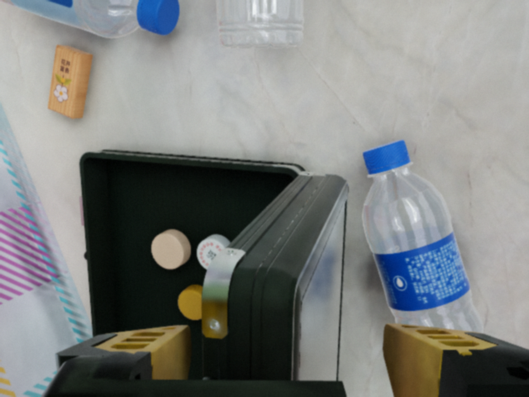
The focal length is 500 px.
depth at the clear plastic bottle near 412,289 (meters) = 0.337
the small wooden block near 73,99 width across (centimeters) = 3.3
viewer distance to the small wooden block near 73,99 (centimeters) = 45.7
